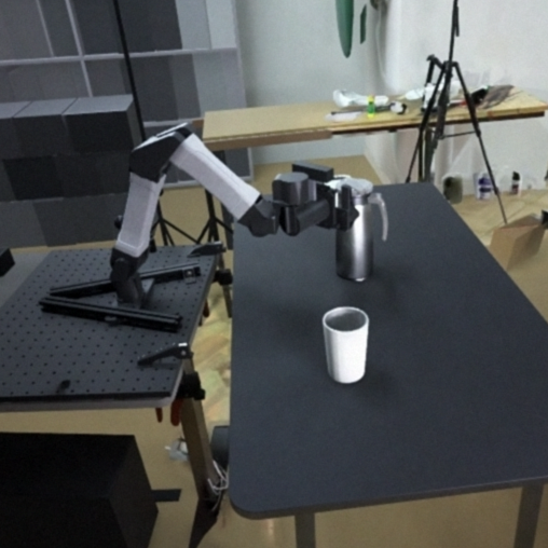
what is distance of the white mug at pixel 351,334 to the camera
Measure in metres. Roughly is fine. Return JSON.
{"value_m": 1.0}
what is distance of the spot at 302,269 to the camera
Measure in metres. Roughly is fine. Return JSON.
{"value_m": 1.5}
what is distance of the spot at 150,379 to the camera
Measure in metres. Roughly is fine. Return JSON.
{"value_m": 1.1}
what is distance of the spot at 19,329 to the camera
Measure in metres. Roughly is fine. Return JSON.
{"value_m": 1.3}
